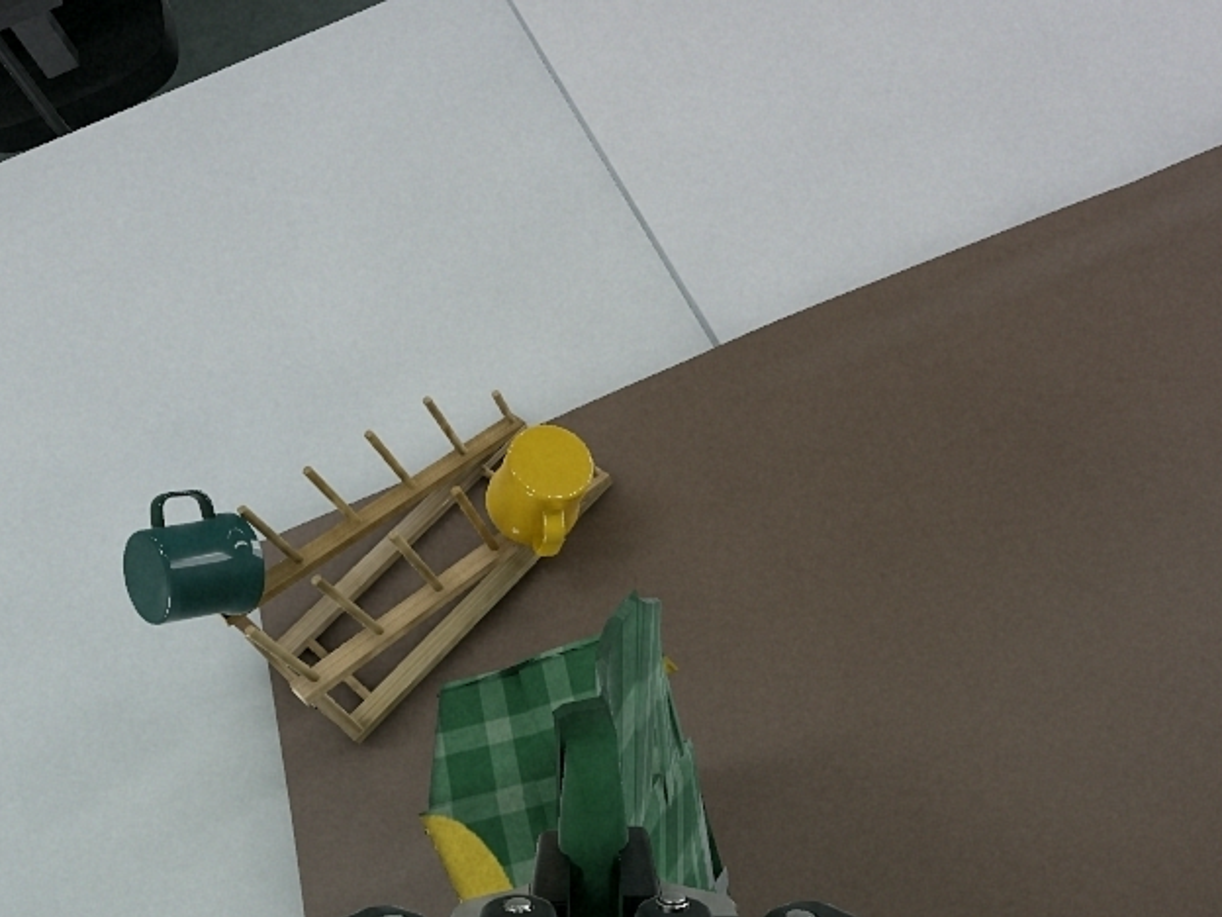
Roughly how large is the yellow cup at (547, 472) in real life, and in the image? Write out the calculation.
Real size: about 9.5 cm
Edge pixels: (512, 538), (570, 433)
Size in the image = sqrt((570 - 512)^2 + (538 - 433)^2) = 120 px
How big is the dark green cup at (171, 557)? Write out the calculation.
Real size: about 9.3 cm
Edge pixels: (123, 563), (260, 546)
Size in the image = sqrt((260 - 123)^2 + (563 - 546)^2) = 138 px
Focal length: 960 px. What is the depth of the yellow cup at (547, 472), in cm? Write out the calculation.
Distance = focal length * real size / size in the image = 960 * 9.5 / 120 = 76.0 cm
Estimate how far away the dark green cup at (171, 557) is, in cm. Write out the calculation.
Distance = focal length * real size / size in the image = 960 * 9.3 / 138 = 64.7 cm
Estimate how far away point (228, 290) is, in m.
1.07
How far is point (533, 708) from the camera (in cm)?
54.4
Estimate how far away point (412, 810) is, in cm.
70.9
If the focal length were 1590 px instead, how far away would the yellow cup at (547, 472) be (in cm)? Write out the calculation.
Distance = focal length * real size / size in the image = 1590 * 9.5 / 120 = 125.9 cm
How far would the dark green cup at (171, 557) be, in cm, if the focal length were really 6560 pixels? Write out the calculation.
Distance = focal length * real size / size in the image = 6560 * 9.3 / 138 = 442.1 cm
